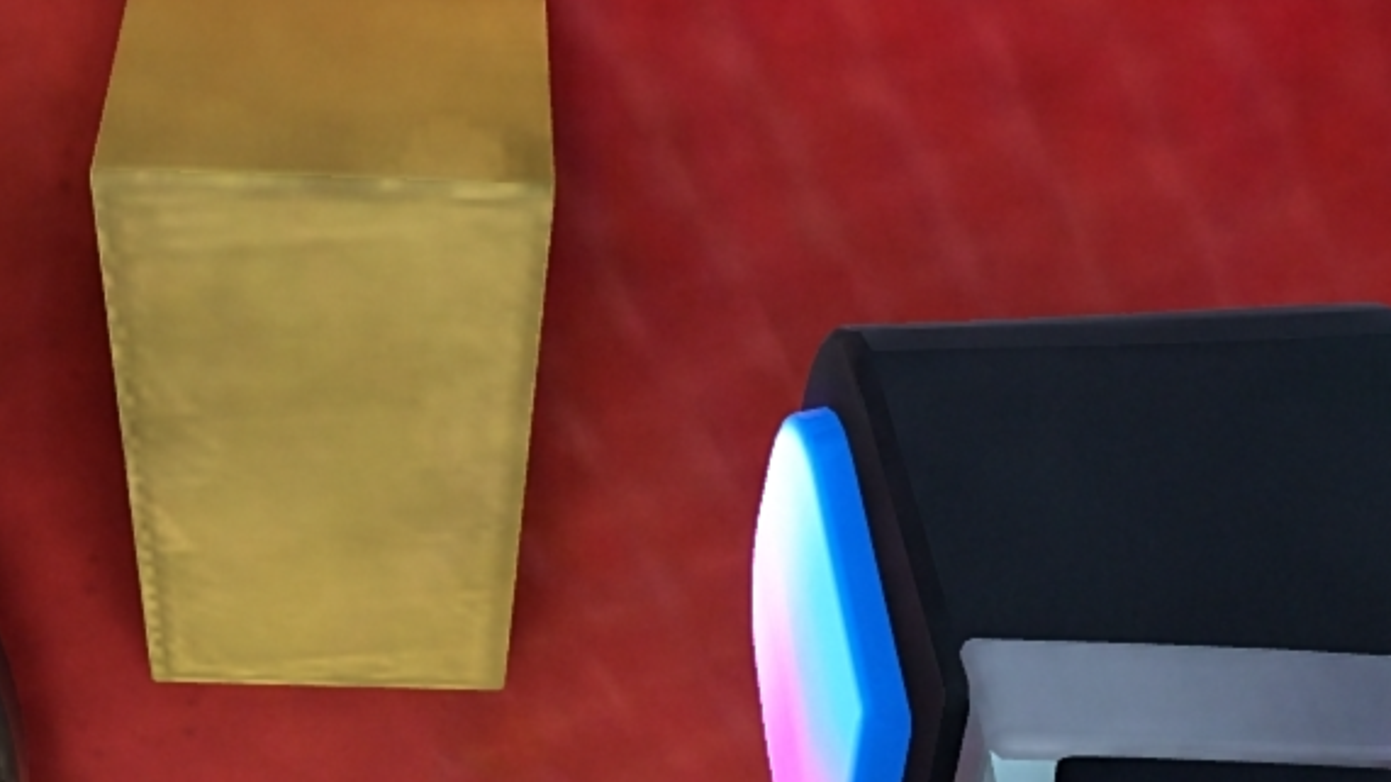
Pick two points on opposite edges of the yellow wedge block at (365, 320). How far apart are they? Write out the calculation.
Actual size ≈ 2.9 cm
Opposite edges: (107, 312), (540, 326)
Size in pixels = √((540 - 107)² + (326 - 312)²) = 433 px
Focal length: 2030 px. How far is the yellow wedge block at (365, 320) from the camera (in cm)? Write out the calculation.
Distance from the camera = focal length × actual size / size in pixels = 2030 × 2.9 / 433 = 13.6 cm
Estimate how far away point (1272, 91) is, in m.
0.153
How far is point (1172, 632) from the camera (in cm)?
7.3
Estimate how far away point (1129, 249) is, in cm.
15.8
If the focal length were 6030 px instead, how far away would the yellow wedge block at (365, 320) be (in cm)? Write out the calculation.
Distance from the camera = focal length × actual size / size in pixels = 6030 × 2.9 / 433 = 40.4 cm
